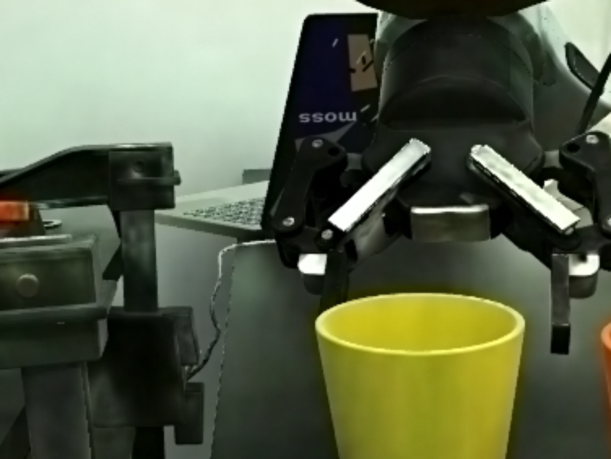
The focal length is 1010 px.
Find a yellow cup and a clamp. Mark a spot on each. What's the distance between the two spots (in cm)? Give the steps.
Yellow cup: pixel (387, 394), depth ≈ 34.9 cm
Clamp: pixel (140, 397), depth ≈ 46.5 cm
Gap across the image ≈ 10.8 cm
Depth gap = 46.5 − 34.9 = 11.6 cm
Total distance = √(gap across the image² + depth gap²) = √(10.8² + 11.6²) = 15.8 cm
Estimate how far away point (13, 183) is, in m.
0.455
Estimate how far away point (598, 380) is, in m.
0.544
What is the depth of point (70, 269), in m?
0.239
